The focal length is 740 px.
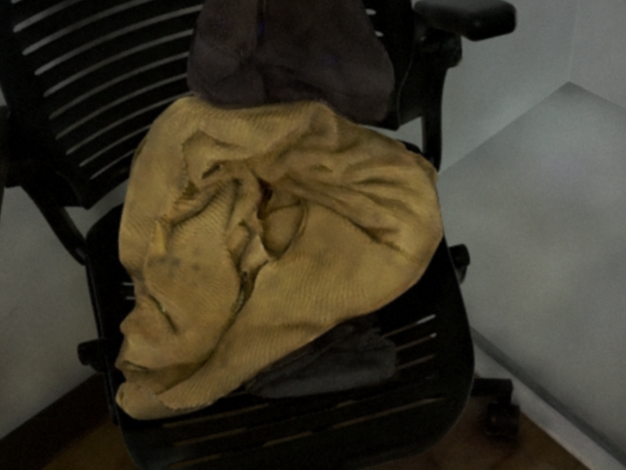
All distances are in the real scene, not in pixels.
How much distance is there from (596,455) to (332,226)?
648mm

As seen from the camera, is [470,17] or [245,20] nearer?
[470,17]

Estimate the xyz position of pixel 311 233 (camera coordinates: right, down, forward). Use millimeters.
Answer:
(-2, -2, 884)

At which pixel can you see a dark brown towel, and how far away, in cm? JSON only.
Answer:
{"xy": [275, 36], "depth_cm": 86.0}

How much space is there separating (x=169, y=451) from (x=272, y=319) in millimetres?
180

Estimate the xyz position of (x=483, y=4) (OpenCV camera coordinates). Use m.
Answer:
(0.160, -0.216, 0.701)

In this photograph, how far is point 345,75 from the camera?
0.90 m

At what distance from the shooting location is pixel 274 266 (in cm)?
86.7

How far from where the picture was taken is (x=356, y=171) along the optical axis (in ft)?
2.92

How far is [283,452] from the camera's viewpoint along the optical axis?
0.76 meters

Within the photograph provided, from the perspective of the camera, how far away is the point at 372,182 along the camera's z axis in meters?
0.89

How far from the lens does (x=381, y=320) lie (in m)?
0.90

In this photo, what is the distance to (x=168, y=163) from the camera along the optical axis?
0.87 meters

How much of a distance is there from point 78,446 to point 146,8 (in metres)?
0.86

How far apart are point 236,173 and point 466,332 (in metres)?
0.32

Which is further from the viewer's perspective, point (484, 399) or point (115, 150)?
point (484, 399)

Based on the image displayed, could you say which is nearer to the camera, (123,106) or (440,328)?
(440,328)

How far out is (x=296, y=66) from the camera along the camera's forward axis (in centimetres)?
90.3

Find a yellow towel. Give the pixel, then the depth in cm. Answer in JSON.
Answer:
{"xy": [305, 242], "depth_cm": 88.5}
